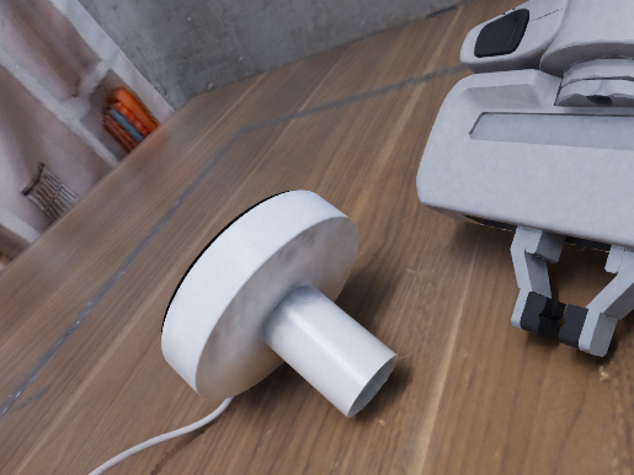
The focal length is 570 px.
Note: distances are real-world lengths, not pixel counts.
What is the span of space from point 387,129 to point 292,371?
11.62 inches

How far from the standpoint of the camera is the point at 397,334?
12.99 inches

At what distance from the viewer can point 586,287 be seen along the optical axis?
0.293 meters

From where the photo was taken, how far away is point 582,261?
1.009 ft

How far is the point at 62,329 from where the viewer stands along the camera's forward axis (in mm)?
534

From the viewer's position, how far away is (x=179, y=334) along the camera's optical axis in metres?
0.268

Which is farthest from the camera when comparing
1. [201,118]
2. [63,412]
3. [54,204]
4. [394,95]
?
[201,118]

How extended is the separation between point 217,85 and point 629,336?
885 mm

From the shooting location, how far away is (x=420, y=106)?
1.865ft

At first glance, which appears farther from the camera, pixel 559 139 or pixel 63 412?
pixel 63 412

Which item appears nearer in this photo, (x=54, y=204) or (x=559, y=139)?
(x=559, y=139)

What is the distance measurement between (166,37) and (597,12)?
0.888 meters

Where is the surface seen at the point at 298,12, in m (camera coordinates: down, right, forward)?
(-0.343, -0.028, 0.872)

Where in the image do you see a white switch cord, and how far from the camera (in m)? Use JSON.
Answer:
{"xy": [227, 403], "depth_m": 0.344}

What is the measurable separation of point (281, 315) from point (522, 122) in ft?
0.505

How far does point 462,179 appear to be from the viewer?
297 millimetres

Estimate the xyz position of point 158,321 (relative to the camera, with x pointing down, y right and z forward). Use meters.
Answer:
(0.067, -0.126, 0.466)

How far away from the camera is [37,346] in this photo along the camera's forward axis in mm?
529

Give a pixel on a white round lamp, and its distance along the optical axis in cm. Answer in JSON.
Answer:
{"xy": [266, 313], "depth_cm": 28.9}
